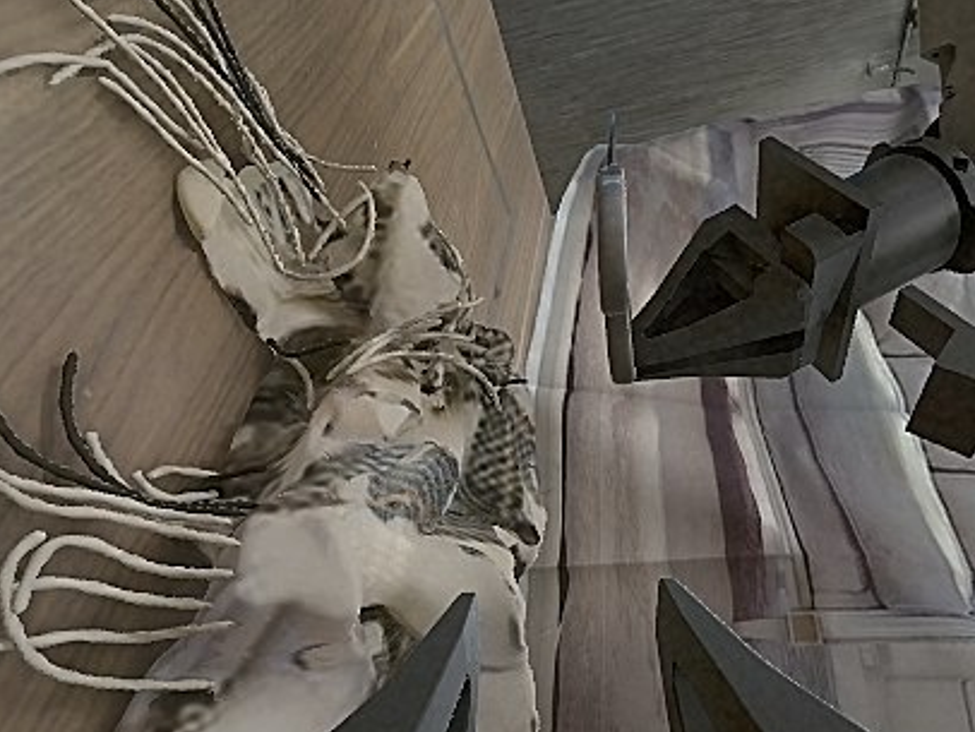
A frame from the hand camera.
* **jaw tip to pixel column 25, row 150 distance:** 235mm
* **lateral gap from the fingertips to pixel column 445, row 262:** 57mm left
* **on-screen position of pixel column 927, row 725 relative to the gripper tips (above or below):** below
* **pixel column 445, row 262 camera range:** 302mm
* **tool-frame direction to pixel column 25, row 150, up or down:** up
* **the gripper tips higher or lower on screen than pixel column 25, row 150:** lower
